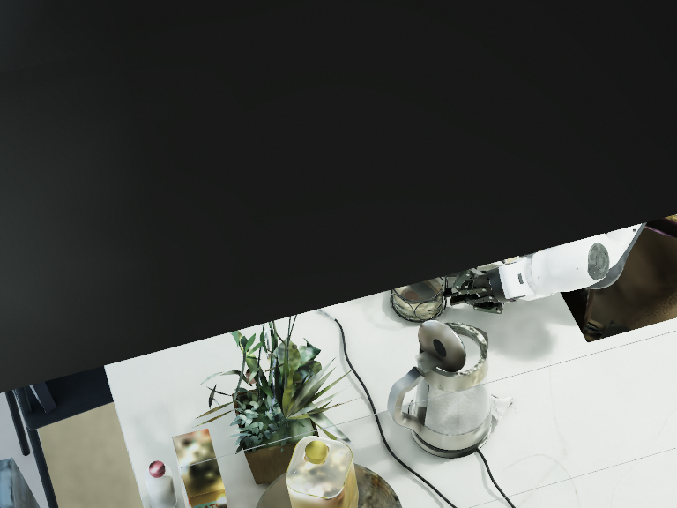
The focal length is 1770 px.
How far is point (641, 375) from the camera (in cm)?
347.1
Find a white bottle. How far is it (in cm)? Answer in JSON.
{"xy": [158, 475], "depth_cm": 322.1}
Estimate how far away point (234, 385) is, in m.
3.485
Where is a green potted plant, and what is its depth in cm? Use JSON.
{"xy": [302, 375], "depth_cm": 325.6}
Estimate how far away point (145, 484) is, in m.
3.342
